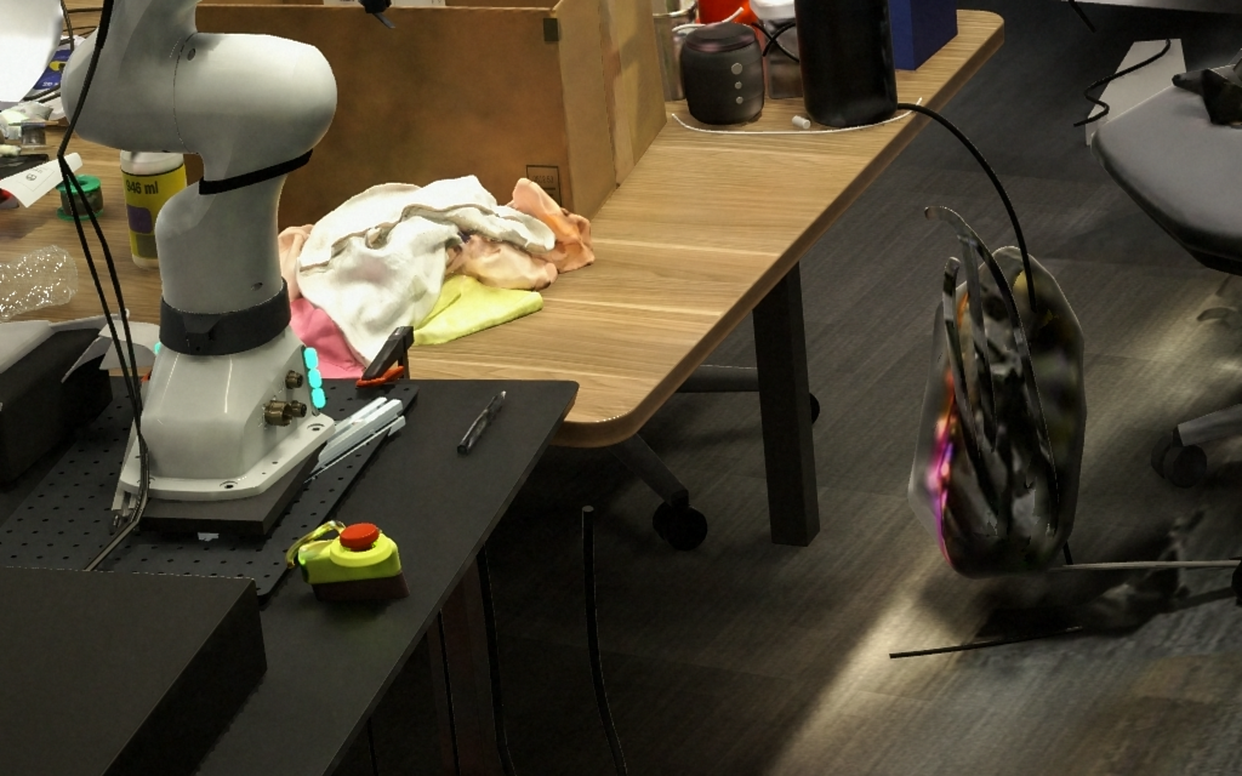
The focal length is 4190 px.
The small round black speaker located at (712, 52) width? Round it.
9cm
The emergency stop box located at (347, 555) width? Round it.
10cm
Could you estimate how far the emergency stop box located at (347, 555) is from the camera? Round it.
360cm
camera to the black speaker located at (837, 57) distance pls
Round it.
472cm
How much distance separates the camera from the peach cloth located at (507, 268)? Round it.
436cm
